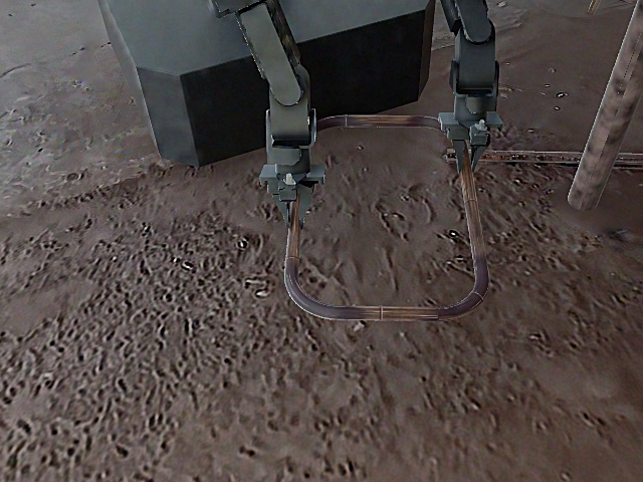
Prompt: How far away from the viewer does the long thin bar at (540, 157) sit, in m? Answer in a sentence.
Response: In camera coordinates, the long thin bar at (540, 157) has a depth of 1.36m.

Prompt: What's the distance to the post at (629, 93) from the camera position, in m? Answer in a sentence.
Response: The post at (629, 93) lies at roughly 1.08m from the camera.

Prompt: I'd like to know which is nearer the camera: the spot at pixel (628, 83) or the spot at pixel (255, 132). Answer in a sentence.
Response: Between the spot at pixel (628, 83) and the spot at pixel (255, 132), the one more in the foreground is the spot at pixel (628, 83).

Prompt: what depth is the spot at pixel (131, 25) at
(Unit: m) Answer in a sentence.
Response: The camera is separated from the spot at pixel (131, 25) by 1.30m.

